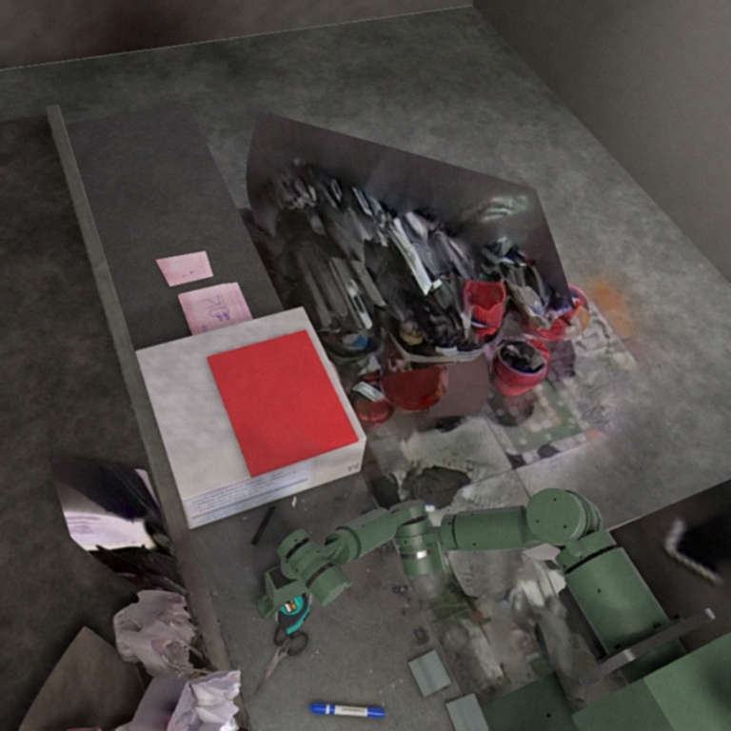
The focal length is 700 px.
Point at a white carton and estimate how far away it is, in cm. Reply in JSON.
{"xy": [180, 366], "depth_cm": 163.2}
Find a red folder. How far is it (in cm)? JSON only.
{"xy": [305, 415], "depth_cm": 157.8}
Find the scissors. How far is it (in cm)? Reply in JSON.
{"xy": [278, 657], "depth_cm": 143.5}
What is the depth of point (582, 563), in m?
1.104
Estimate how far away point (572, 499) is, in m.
1.106
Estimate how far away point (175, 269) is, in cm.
200.9
